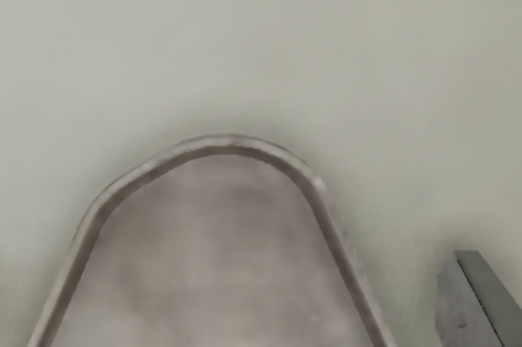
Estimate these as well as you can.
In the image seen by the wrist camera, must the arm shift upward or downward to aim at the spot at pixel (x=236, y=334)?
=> down
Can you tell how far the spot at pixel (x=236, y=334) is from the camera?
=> about 7.0 in
